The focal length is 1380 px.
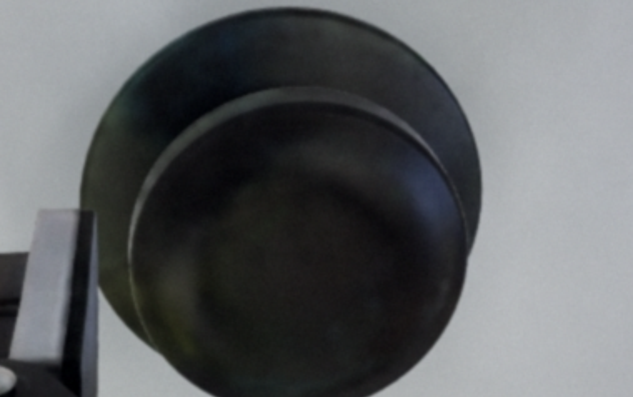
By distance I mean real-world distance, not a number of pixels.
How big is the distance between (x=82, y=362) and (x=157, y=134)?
0.241 ft

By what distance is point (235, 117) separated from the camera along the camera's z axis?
176mm

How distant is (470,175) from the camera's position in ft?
0.67

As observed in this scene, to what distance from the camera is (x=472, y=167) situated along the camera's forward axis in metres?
0.20

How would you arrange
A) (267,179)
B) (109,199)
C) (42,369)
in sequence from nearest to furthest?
(42,369)
(267,179)
(109,199)

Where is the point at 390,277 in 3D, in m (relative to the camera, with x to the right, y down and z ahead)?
(0.010, 0.010, 0.182)

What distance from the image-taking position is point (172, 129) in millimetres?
192

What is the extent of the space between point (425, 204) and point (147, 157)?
4.0 cm

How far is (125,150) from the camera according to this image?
193 mm

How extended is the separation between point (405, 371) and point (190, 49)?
0.05 m

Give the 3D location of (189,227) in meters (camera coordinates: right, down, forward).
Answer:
(-0.016, 0.004, 0.176)

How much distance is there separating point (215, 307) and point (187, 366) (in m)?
0.01

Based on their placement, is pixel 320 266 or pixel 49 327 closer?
pixel 49 327

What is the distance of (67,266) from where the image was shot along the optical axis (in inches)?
5.39

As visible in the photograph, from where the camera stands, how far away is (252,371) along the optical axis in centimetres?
18.5

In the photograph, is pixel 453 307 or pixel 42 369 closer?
pixel 42 369

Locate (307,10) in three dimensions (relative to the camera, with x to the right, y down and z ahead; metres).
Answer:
(-0.001, -0.026, 0.192)

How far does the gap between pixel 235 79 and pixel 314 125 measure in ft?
0.07

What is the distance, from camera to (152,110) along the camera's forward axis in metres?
0.19

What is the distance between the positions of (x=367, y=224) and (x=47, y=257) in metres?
0.05

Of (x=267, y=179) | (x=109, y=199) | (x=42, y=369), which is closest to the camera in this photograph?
(x=42, y=369)

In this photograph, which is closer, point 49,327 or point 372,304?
point 49,327

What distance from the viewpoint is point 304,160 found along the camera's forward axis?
17.5 centimetres
